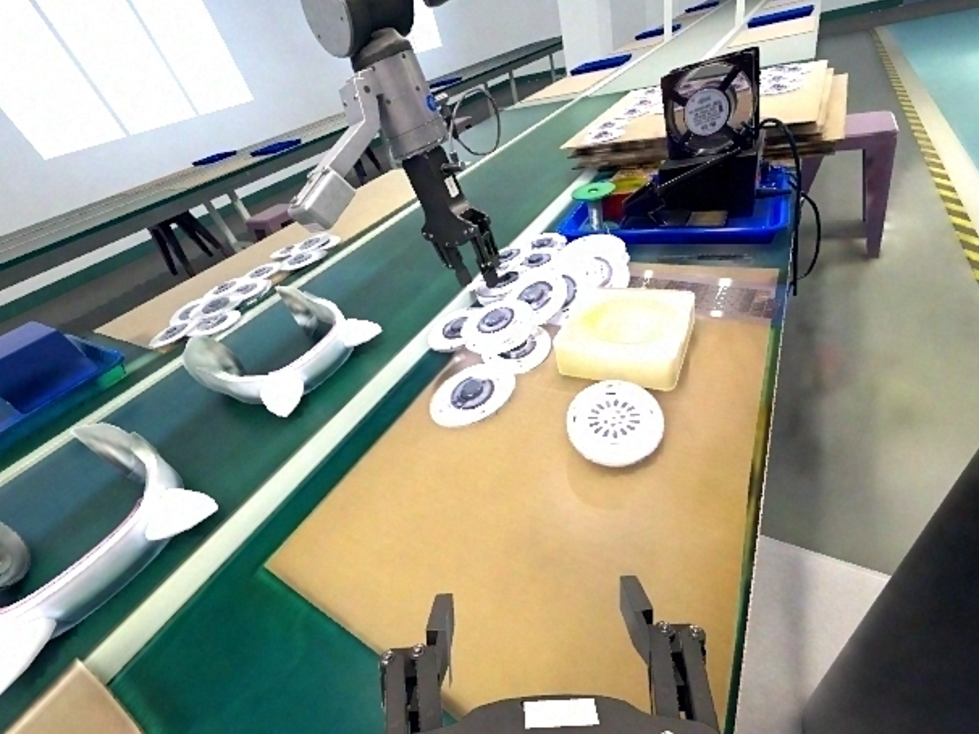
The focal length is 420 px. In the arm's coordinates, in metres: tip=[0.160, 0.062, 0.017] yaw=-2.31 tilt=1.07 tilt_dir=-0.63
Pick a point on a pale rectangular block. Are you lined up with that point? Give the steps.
Pale rectangular block: pixel (650, 327)
Where the gripper would land, going straight down: (573, 680)
Error right in the image ≈ 0.129 m
Error up in the image ≈ 0.288 m
Image right, in the arm's axes = (cos(yaw), sin(yaw)) = (cos(-2.31), sin(-2.31)) = (-0.674, -0.739)
Image up, in the arm's axes = (-sin(yaw), cos(yaw)) = (0.739, -0.674)
Move = error right × image right + error up × image up = 0.129 × (-0.674, -0.739) + 0.288 × (0.739, -0.674) = (0.126, -0.289) m
Goal = tip + move = (0.160, 0.062) + (0.126, -0.289) = (0.286, -0.227) m
Distance to move = √(0.126² + (-0.289)²) = 0.315 m
Lined up (within 0.02 m)? 0.315 ≥ 0.02, so no
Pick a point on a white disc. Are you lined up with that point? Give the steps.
White disc: pixel (626, 422)
Where the gripper would land, going straight down: (573, 680)
Error right in the image ≈ 0.074 m
Error up in the image ≈ 0.173 m
Image right, in the arm's axes = (cos(yaw), sin(yaw)) = (cos(-2.31), sin(-2.31)) = (-0.674, -0.739)
Image up, in the arm's axes = (-sin(yaw), cos(yaw)) = (0.739, -0.674)
Move = error right × image right + error up × image up = 0.074 × (-0.674, -0.739) + 0.173 × (0.739, -0.674) = (0.078, -0.171) m
Goal = tip + move = (0.160, 0.062) + (0.078, -0.171) = (0.238, -0.109) m
Distance to move = √(0.078² + (-0.171)²) = 0.188 m
Lined up (within 0.02 m)? 0.188 ≥ 0.02, so no
